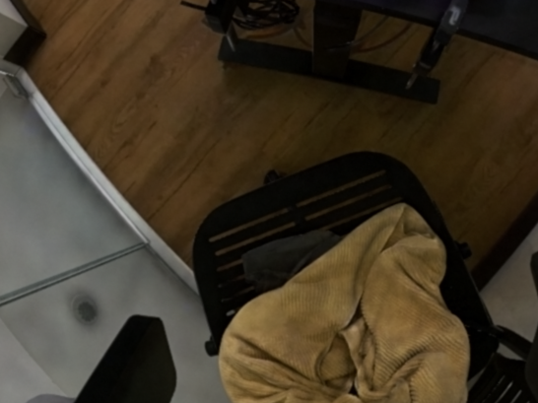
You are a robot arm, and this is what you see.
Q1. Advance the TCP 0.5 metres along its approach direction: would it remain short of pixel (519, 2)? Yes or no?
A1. No.

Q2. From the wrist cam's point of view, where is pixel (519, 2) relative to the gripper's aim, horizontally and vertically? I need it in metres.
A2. 0.209 metres to the right and 0.135 metres up.

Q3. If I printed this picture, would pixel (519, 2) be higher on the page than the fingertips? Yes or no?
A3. Yes.

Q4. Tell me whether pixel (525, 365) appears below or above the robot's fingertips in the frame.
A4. Below.

